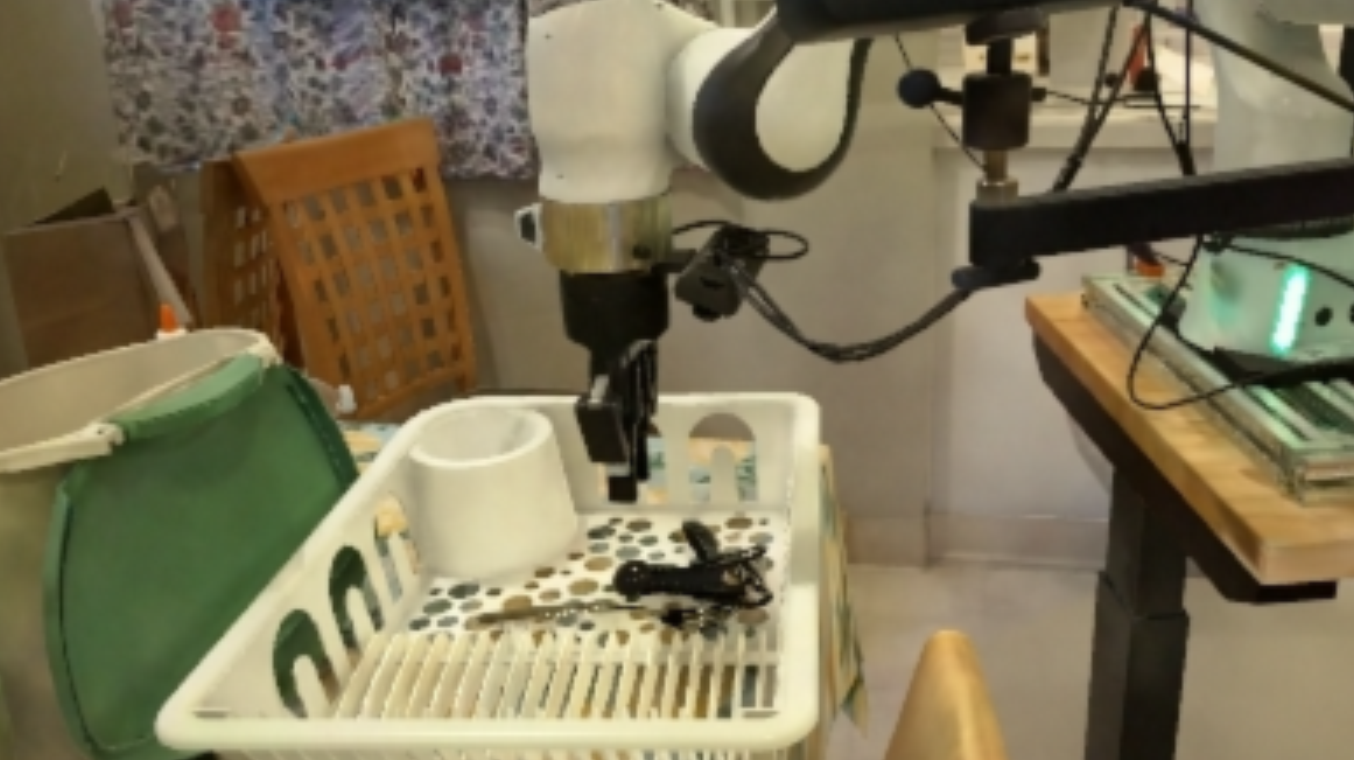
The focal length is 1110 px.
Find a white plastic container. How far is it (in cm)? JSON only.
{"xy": [509, 509], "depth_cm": 88.8}
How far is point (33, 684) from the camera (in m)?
0.67
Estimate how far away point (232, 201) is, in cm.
175.6
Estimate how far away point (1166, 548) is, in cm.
107.7
